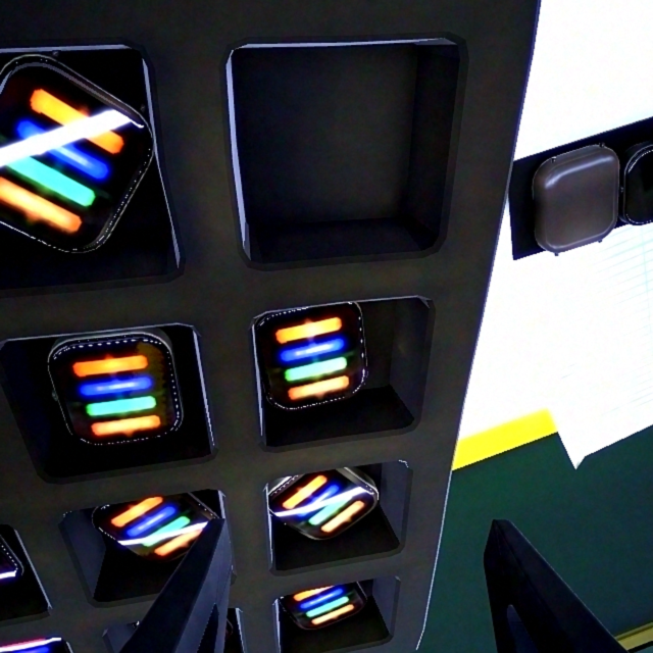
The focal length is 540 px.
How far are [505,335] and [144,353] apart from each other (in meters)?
0.21

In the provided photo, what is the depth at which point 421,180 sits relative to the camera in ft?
0.58

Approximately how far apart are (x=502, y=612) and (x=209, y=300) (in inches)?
4.42

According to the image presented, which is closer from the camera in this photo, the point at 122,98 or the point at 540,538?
the point at 122,98

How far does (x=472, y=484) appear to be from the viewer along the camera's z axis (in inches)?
17.07

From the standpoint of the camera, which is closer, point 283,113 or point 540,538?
point 283,113

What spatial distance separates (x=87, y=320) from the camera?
6.34 inches

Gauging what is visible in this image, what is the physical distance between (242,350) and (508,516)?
378 mm

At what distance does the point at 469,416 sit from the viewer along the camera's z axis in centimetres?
34.5

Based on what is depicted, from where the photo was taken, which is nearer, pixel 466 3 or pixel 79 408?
pixel 466 3

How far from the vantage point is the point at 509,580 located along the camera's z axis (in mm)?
98

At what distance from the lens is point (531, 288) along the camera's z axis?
0.30 metres

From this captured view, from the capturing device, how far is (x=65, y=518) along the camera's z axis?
0.680 ft

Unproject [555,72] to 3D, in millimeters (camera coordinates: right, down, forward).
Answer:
(102, -113, 241)

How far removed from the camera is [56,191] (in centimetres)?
15.1

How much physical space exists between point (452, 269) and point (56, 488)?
0.16m

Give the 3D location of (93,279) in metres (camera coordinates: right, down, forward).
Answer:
(-0.068, -0.014, 0.158)
